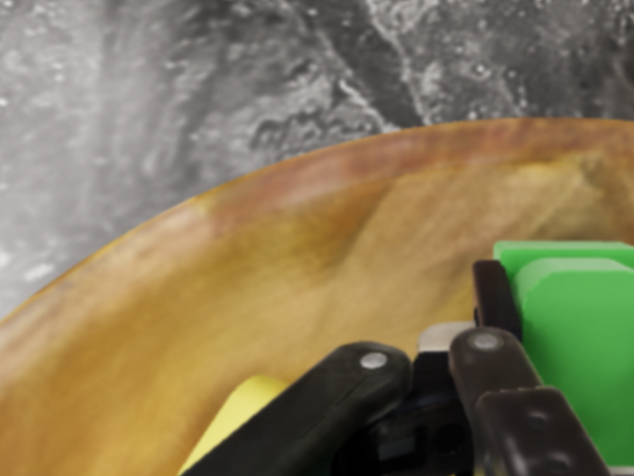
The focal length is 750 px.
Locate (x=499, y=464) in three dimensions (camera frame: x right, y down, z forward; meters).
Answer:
(0.022, 0.027, 0.088)

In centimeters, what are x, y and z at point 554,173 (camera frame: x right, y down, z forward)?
(5.4, -1.5, 16.6)

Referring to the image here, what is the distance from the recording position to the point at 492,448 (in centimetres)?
9.1

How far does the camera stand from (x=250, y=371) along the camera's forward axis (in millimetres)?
199

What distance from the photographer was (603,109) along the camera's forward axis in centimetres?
25.5

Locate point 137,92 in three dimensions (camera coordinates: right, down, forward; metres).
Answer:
(-0.063, -0.053, 0.284)

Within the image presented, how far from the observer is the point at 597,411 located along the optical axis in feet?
0.448

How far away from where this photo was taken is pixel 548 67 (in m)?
0.263

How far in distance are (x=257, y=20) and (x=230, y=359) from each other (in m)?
0.144

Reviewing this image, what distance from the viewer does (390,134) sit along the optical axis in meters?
0.169

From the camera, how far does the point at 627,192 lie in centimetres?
16.6

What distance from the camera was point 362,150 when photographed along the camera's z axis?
16.8cm

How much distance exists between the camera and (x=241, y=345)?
7.56 inches
